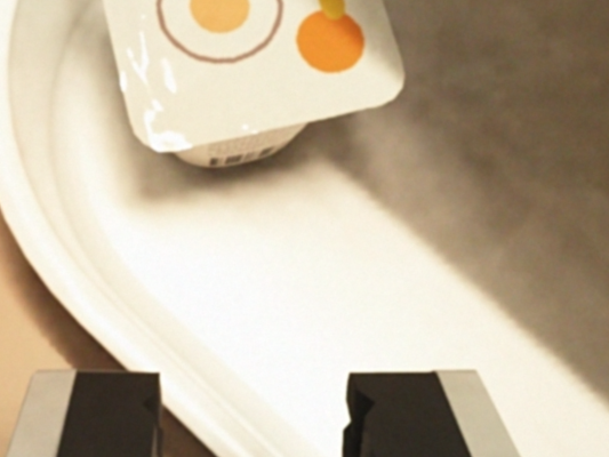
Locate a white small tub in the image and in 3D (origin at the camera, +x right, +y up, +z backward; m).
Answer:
(248, 0), at (-0.013, 0.053, -0.187)

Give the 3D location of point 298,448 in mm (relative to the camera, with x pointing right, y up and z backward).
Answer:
(-2, -59, -225)

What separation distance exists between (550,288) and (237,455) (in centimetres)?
11.7

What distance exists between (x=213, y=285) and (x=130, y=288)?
23mm

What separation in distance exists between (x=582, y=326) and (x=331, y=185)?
8.1 cm

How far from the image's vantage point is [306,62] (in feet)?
0.611

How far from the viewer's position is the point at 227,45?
0.601 ft

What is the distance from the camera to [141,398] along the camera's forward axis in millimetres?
89

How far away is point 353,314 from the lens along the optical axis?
23.7 centimetres

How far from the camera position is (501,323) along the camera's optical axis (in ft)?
0.800

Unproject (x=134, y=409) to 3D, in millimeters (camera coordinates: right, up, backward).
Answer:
(-18, -19, -87)

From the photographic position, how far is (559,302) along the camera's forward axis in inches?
9.78

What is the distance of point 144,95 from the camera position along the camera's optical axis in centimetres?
17.8

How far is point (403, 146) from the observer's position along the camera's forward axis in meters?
0.251

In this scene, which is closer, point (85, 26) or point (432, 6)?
point (85, 26)

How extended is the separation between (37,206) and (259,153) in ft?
0.240
